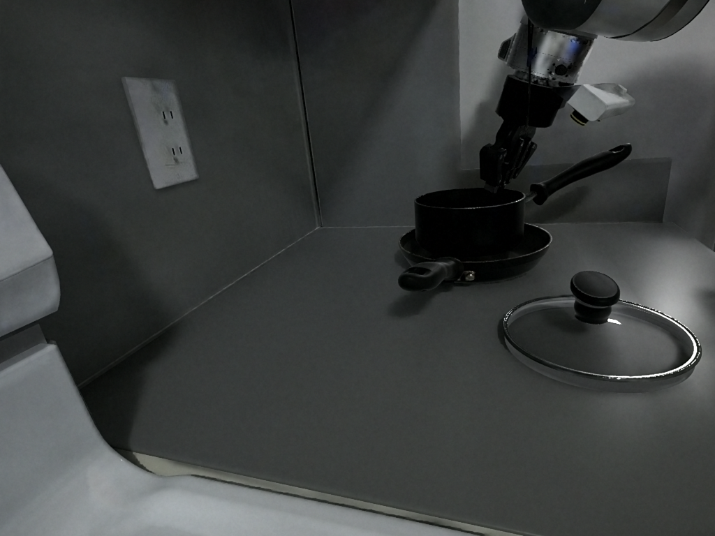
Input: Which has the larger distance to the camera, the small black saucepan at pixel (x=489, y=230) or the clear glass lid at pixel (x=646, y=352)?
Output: small black saucepan
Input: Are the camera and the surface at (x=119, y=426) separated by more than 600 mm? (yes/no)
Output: no
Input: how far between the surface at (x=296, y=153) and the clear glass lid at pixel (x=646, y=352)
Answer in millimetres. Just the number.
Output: 627
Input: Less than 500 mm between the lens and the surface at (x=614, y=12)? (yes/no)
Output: yes
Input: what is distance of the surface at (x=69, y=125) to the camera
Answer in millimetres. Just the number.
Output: 360
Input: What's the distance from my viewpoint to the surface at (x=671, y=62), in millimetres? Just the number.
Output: 589
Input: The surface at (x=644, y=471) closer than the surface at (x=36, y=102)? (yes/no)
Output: yes
